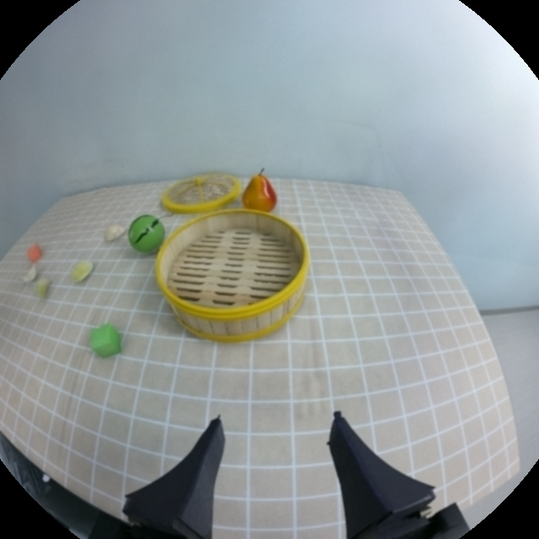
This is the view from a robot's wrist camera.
hand move to the green striped watermelon located at (139, 238) ... Left 234 millimeters, then up 89 millimeters, then forward 270 millimeters
the green block located at (103, 338) horizontal offset from tool tip ... Left 228 millimeters
end effector lateral offset to the spot at (141, 350) ... Left 181 millimeters
the yellow rimmed bamboo steamer located at (242, 319) L-R distance from jaws ... Left 35 millimeters
distance from fingertips to the orange red pear located at (259, 195) ... 417 millimeters
the spot at (141, 350) offset from fingertips along pointing direction ... 149 millimeters
forward gripper travel left to the yellow rimmed bamboo steamer located at (242, 319) ... 144 millimeters
